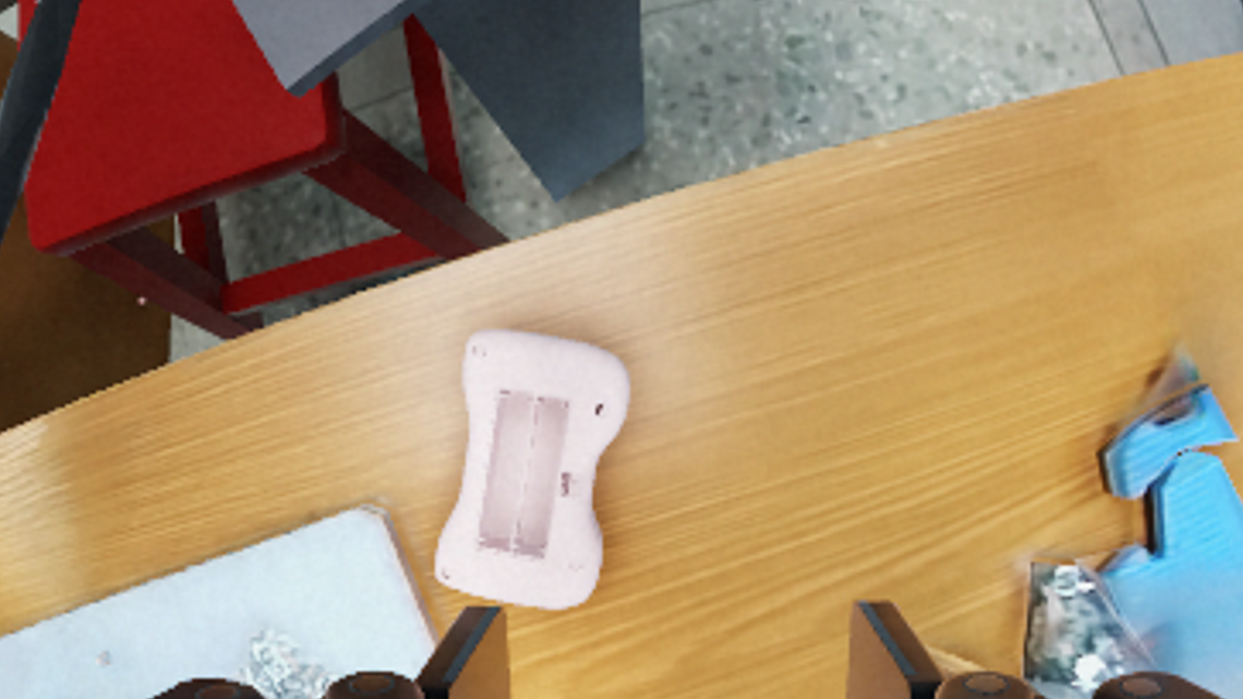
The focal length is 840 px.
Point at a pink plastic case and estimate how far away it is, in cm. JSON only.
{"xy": [542, 522], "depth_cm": 26.4}
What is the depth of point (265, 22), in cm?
25.1
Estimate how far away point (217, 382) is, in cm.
26.3
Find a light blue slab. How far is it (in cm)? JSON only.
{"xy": [1179, 577], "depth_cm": 25.4}
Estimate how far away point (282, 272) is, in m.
0.844
